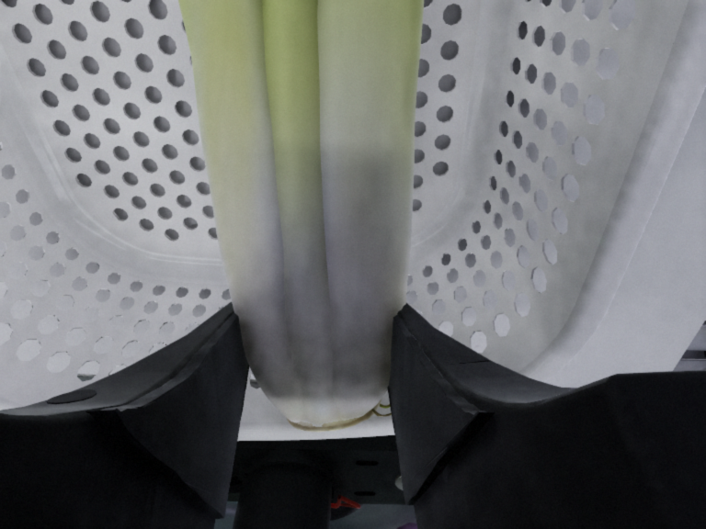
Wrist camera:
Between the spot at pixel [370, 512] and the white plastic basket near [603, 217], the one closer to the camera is the white plastic basket near [603, 217].
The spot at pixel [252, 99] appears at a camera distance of 9.6 centimeters.
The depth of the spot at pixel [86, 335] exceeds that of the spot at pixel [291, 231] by 9.0 centimeters.
